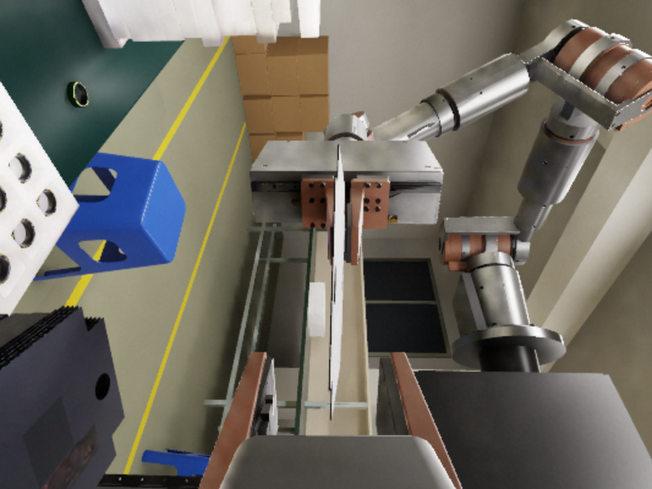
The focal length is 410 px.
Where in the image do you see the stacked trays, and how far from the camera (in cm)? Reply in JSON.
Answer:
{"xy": [204, 14], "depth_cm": 40.1}

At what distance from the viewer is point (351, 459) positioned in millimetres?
43

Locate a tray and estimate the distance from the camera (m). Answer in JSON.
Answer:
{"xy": [312, 29], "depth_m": 0.409}

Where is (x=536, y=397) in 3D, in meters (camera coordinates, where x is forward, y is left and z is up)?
(0.551, -0.285, -0.208)

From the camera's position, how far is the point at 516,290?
2.287ft

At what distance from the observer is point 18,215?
298mm

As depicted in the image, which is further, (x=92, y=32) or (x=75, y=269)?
(x=75, y=269)

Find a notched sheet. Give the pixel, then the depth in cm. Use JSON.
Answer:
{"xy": [37, 440], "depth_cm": 18.8}

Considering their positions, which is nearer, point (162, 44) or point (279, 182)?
point (279, 182)

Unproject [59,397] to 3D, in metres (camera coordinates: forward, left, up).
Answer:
(0.203, 0.134, -0.077)

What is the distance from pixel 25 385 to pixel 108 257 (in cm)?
135.9

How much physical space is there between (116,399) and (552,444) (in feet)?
1.669

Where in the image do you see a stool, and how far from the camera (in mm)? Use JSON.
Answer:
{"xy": [140, 210], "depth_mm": 1142}

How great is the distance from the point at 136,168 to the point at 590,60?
1156 mm

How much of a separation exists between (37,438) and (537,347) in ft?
2.164

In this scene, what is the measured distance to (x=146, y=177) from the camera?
3.953 feet

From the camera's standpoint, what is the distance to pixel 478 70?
509 mm

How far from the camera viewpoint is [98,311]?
170.6 centimetres

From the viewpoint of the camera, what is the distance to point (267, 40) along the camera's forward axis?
427mm

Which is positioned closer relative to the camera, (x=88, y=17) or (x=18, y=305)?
(x=88, y=17)

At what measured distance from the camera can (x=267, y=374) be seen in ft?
0.353
